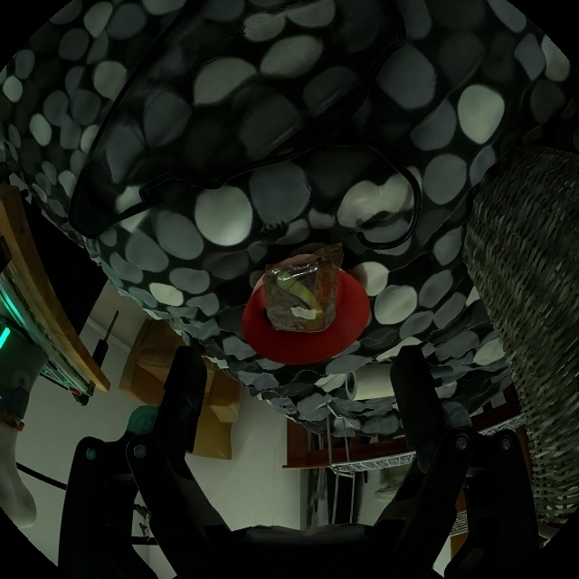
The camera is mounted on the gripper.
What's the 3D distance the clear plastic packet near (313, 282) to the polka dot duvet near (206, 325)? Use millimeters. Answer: 184 mm
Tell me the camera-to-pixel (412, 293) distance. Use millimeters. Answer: 246 mm
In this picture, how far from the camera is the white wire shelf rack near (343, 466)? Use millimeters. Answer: 433 mm
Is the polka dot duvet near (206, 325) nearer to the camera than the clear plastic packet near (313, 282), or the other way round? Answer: the clear plastic packet
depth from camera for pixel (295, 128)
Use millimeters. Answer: 130 mm
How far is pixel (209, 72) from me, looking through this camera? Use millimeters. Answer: 99 mm
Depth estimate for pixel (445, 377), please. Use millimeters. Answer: 462 mm
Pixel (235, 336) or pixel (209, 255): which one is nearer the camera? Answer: pixel (209, 255)
